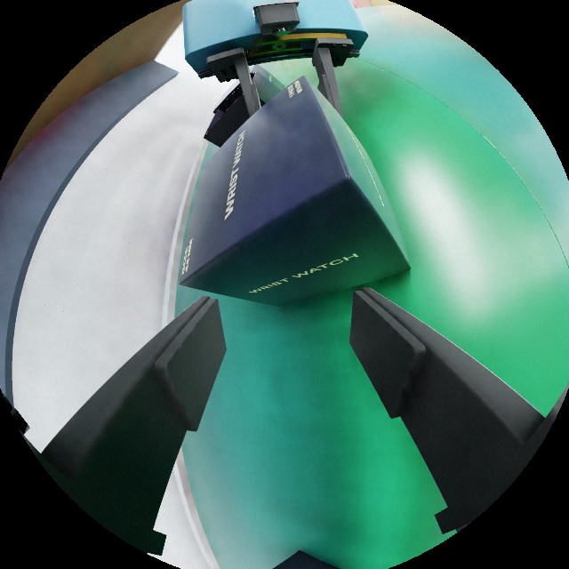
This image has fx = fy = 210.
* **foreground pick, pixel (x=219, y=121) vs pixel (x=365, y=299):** Pixel (x=365, y=299).
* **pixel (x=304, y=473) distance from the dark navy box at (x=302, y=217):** 15.0 centimetres.
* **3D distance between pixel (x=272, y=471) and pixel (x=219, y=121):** 34.5 centimetres.
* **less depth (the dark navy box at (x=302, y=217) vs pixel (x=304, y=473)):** The dark navy box at (x=302, y=217).
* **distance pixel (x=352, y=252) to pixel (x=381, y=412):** 8.0 centimetres.
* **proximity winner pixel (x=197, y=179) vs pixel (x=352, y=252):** Pixel (x=352, y=252).
